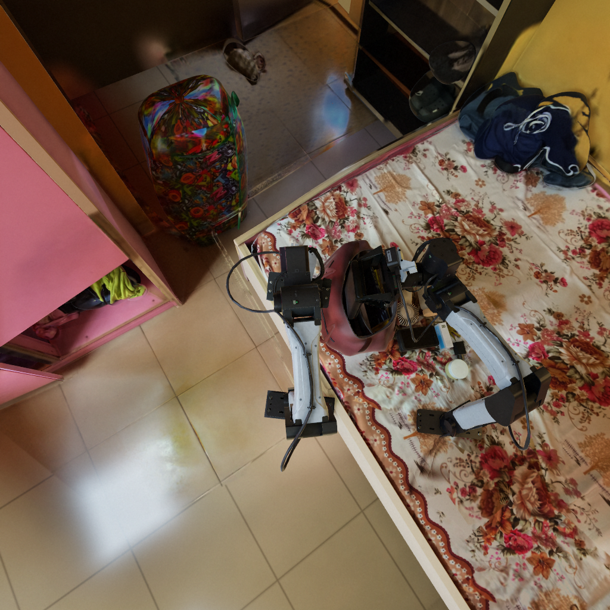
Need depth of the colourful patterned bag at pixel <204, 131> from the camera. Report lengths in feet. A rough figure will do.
4
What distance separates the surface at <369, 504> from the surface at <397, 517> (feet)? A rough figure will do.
1
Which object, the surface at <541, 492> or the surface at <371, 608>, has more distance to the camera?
surface at <371, 608>
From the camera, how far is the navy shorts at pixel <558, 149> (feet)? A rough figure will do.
4
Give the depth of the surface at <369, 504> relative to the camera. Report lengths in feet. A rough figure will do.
4
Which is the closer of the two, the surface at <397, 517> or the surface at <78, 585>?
surface at <397, 517>
